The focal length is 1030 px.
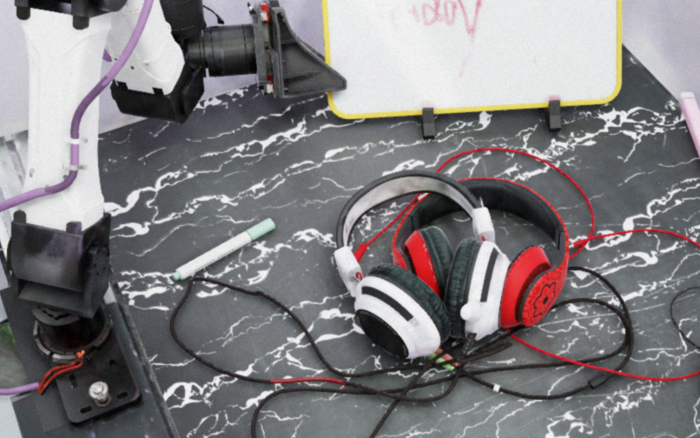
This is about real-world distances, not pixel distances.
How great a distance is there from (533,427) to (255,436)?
262 millimetres

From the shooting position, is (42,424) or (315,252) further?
(315,252)

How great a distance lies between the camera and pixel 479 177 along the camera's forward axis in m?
1.117

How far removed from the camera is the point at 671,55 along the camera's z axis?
126.0 centimetres

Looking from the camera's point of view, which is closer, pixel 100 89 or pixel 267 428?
pixel 100 89

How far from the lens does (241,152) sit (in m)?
1.193

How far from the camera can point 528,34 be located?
1.188 m

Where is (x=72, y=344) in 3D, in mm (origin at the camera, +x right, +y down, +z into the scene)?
(-267, 121, 994)

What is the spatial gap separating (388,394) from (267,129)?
1.269 ft

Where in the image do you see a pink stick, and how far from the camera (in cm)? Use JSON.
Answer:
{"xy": [694, 121], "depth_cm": 119.9}

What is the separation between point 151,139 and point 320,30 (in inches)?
10.63

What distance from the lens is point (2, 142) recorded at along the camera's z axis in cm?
121.2

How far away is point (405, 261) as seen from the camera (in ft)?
3.295

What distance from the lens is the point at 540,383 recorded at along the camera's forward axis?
3.278 ft

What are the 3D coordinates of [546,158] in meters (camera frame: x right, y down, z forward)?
(0.228, -0.070, 1.184)

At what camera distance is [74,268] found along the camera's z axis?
0.927m

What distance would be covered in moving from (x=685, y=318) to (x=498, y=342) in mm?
197

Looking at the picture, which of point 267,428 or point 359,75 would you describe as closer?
point 267,428
